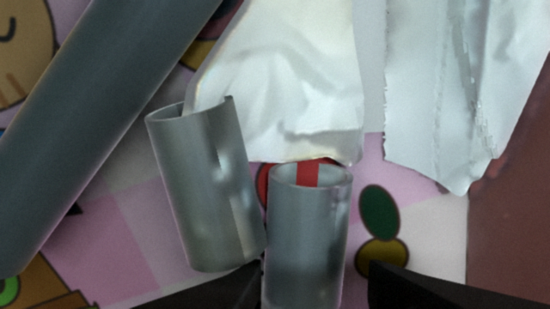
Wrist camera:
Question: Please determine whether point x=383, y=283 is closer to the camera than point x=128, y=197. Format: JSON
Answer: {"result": true}

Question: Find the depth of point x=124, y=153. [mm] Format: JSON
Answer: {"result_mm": 159}

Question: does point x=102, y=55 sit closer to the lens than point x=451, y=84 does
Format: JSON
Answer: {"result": true}

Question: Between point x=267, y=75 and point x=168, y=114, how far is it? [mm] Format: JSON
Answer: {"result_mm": 33}

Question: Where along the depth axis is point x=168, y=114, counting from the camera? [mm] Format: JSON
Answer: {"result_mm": 150}

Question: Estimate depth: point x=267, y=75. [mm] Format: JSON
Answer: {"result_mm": 144}

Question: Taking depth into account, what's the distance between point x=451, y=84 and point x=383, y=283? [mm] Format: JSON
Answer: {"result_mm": 63}

